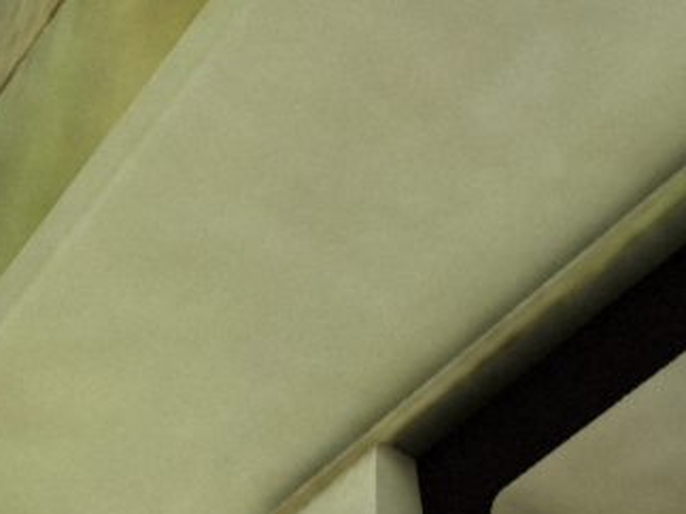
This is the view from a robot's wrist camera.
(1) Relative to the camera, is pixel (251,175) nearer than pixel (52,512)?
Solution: yes
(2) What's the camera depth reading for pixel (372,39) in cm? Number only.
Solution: 48.0
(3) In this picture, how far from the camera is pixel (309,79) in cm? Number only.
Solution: 48.9
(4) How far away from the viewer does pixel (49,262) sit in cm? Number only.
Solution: 53.4
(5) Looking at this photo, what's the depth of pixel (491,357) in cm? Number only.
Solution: 55.0
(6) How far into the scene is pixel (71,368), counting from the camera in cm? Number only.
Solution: 57.0
